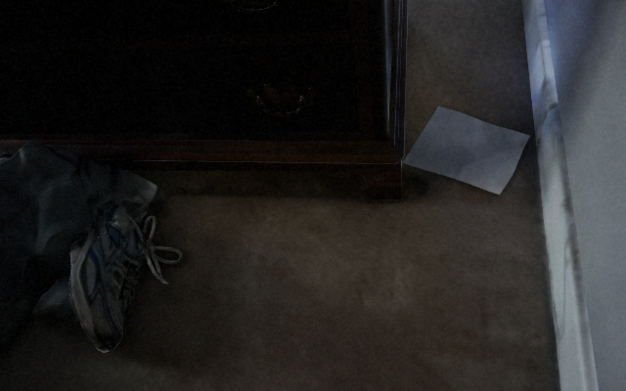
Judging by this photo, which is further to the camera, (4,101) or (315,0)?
(4,101)

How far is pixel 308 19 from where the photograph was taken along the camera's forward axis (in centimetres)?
67.8

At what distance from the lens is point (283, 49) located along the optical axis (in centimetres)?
72.6

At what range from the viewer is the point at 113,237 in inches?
33.53

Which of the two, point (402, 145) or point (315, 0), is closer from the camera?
point (315, 0)

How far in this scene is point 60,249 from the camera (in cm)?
84.9

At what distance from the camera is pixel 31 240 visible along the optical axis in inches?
32.43

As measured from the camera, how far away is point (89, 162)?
2.985 ft

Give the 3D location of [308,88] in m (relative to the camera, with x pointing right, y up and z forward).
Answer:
(-0.006, 0.147, 0.775)

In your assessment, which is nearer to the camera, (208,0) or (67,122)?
(208,0)

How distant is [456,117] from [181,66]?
49.8 cm

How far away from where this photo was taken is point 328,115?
814mm

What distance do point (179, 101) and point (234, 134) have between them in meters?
0.094

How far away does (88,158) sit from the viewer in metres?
0.920

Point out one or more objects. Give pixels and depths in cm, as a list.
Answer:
- white sheet (472, 163): 93.6 cm
- dresser drawer (248, 87): 78.7 cm
- sneaker (114, 266): 82.4 cm

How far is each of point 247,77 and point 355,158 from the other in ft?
0.652

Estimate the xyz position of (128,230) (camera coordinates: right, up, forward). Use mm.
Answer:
(-284, -54, 870)

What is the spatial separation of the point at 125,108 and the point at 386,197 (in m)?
0.430
